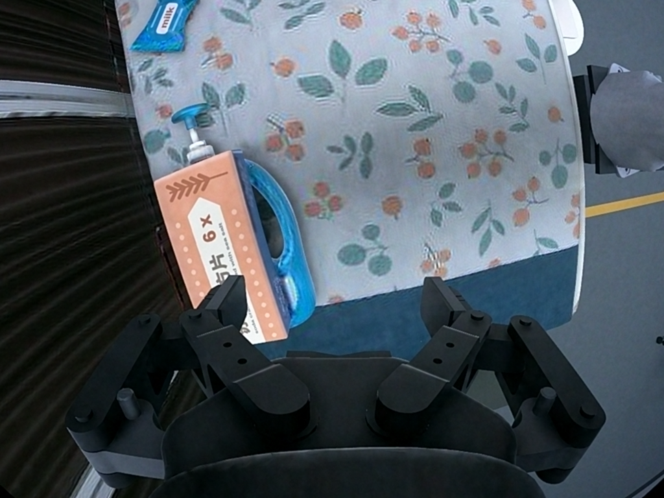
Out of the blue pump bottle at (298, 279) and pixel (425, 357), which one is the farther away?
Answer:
blue pump bottle at (298, 279)
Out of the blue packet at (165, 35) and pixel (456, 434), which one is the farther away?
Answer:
blue packet at (165, 35)
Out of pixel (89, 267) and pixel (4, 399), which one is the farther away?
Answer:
pixel (89, 267)
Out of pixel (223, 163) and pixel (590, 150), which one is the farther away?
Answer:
pixel (590, 150)
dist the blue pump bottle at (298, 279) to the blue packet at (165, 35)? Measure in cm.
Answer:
35.5
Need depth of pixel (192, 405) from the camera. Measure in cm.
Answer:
53.2
